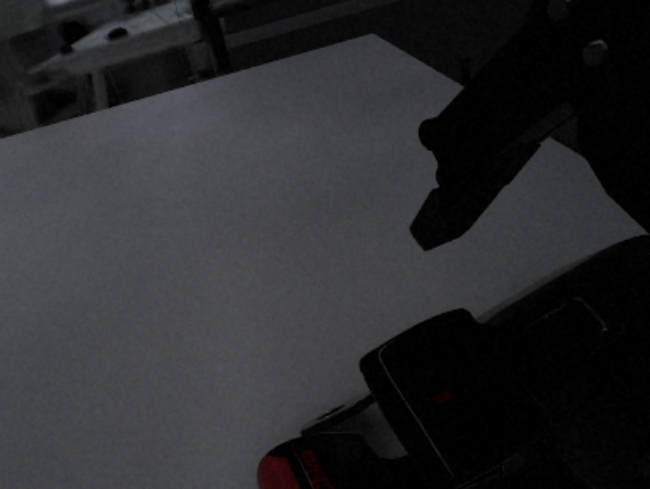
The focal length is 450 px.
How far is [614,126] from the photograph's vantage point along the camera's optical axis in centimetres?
8.5

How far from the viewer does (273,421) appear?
210 millimetres

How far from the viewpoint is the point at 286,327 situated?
0.868 feet

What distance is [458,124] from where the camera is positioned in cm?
11.5

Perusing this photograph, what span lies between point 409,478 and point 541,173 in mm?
272

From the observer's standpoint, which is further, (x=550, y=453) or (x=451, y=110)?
(x=550, y=453)

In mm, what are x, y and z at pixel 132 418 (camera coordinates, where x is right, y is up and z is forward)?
(-103, -93, 222)

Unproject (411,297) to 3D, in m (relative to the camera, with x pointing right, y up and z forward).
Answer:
(0.048, -0.032, 0.272)

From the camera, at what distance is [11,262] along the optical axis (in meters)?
0.39

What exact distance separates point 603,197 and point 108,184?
1.564 feet

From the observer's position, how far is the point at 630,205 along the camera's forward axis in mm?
86

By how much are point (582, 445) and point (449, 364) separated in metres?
0.05

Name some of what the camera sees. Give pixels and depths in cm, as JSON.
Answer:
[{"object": "black buckle", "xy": [485, 402], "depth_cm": 15.4}]

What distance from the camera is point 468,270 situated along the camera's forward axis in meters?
0.28

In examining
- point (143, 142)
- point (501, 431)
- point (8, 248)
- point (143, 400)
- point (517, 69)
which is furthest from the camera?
point (143, 142)

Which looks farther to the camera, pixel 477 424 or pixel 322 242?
pixel 322 242

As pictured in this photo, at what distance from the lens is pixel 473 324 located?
0.546 ft

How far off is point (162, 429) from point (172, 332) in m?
0.07
